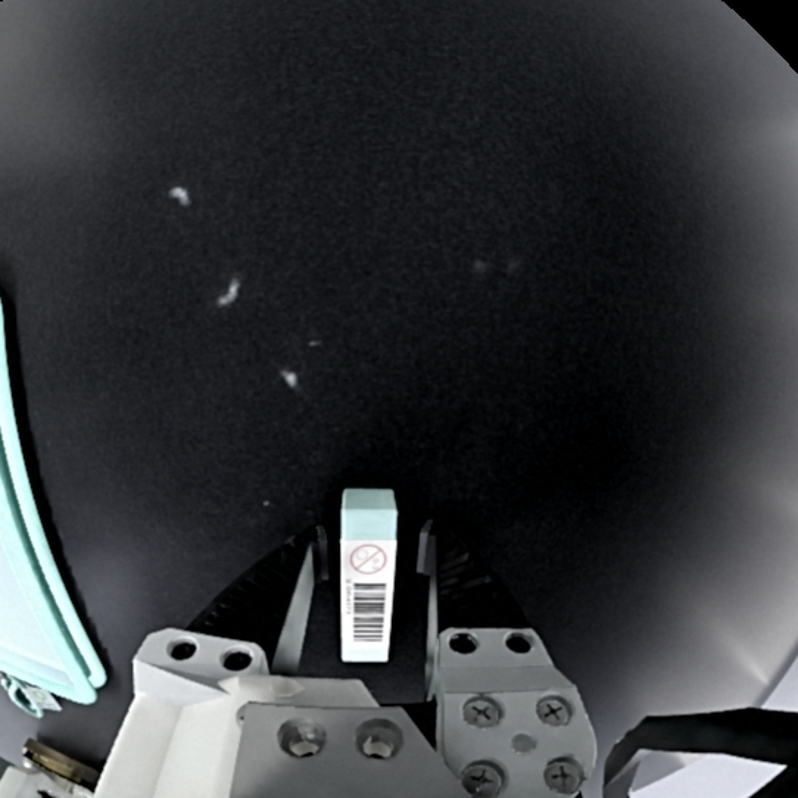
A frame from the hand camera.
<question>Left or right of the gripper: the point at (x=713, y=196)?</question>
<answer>Right.</answer>
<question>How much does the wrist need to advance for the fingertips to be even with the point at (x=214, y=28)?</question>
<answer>0.4 inches.</answer>
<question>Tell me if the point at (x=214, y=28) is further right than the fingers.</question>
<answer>No.</answer>
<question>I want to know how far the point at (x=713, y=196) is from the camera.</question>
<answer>3.3 inches.</answer>
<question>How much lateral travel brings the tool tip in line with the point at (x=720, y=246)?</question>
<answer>5.0 inches to the right.</answer>
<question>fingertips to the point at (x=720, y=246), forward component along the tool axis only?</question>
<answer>0.3 inches.</answer>
